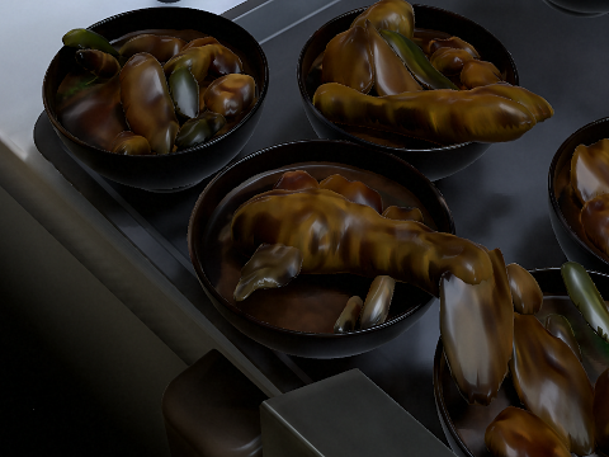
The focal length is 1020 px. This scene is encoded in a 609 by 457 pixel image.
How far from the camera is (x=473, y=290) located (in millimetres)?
376

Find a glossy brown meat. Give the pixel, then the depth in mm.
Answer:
(410, 118), 456 mm

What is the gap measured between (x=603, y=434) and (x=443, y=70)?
0.202 metres

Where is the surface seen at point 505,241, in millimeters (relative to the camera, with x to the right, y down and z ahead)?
(96, 6, 483)

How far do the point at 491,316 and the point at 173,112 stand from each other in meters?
0.183

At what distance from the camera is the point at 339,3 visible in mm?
604

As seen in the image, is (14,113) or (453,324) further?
(14,113)

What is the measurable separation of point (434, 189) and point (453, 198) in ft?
0.234

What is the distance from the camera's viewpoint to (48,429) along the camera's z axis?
93.7cm

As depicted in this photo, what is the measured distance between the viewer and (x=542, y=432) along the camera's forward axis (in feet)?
1.181

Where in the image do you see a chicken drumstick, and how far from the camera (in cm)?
(405, 245), 39.4 cm

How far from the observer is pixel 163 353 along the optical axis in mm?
546

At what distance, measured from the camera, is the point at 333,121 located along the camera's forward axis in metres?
0.470

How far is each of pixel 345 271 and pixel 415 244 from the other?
0.103 ft

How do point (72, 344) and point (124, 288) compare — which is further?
point (72, 344)

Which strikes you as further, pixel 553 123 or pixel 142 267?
pixel 553 123

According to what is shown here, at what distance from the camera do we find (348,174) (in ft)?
1.495

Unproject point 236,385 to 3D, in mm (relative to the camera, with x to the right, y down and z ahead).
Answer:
(-30, 68, 446)

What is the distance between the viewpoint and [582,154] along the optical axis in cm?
45.0
